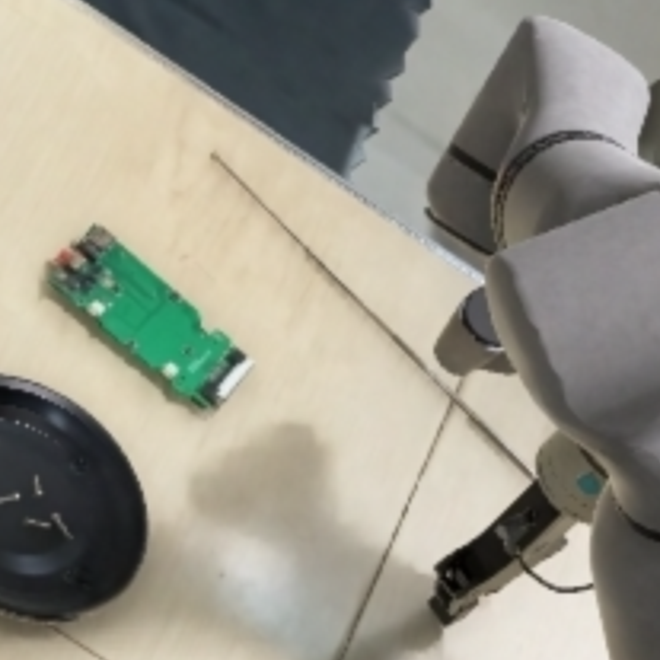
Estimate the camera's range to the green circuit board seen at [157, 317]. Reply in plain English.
Relative to the camera, the green circuit board seen at [157, 317] sits at a depth of 2.17 meters.

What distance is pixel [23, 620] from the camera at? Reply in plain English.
The estimated depth of pixel [23, 620] from the camera is 2.00 meters.

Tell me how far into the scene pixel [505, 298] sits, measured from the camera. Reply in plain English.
From the lens, pixel [505, 298] is about 1.50 meters away.

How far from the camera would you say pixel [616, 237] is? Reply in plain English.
Pixel [616, 237] lies at roughly 1.50 meters from the camera.

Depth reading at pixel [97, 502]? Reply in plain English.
The z-distance from the camera to pixel [97, 502] is 2.08 meters.

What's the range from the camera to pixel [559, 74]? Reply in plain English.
Looking through the camera, pixel [559, 74] is about 1.72 meters away.

